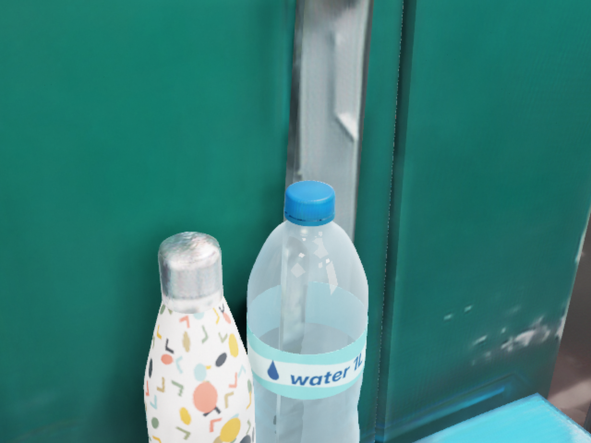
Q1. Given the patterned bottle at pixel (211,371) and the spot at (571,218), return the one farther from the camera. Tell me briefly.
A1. Looks like the spot at (571,218).

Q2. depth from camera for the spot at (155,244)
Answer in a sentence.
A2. It's 42.8 centimeters away.

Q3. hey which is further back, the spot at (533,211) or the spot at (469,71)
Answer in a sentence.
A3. The spot at (533,211) is more distant.

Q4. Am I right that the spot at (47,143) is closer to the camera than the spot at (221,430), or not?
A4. yes

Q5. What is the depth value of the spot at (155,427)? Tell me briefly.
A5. Approximately 43.2 centimeters.

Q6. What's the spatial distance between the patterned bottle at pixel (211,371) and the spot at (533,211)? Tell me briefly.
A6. Approximately 33.7 centimeters.

